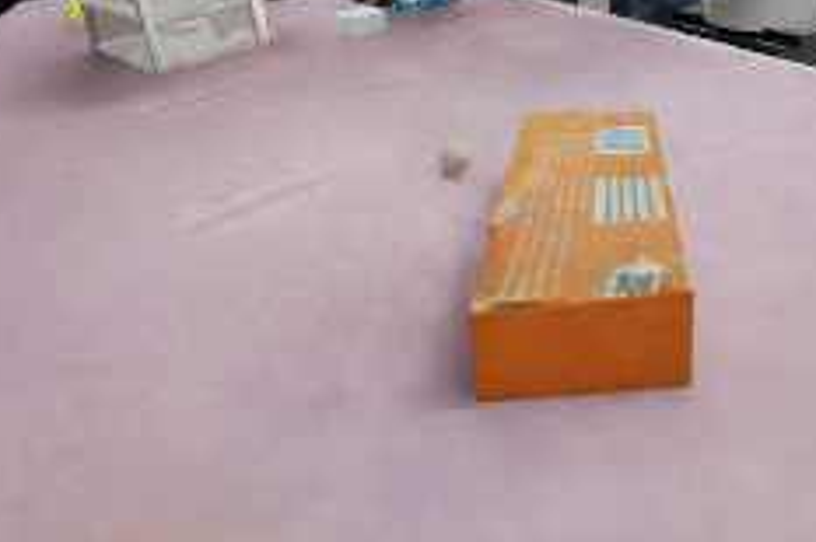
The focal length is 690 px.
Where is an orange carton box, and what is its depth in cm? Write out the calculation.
Pixel: (604, 267)
Edge pixels: (483, 257), (689, 257)
Apparent span = 689 - 483 = 206 px
Real span ≈ 8.7 cm
Depth = focal length * real span / apparent span = 690 * 8.7 / 206 = 29.1 cm
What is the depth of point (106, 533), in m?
0.24
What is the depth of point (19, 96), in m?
0.74
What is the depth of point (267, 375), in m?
0.31
